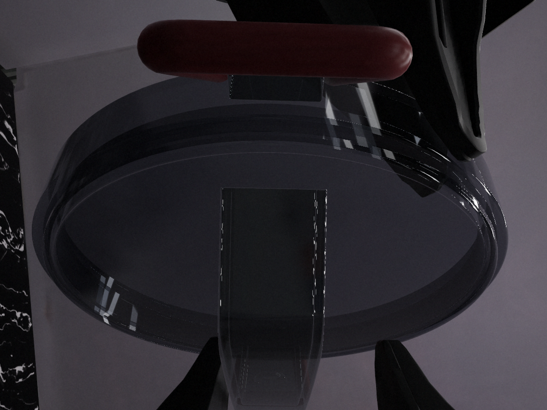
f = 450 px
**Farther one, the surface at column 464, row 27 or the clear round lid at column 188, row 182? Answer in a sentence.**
I think the surface at column 464, row 27.

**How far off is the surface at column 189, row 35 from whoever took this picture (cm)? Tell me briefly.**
Around 5.8 cm.

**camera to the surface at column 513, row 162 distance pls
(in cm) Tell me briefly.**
Somewhere near 67.9 cm.

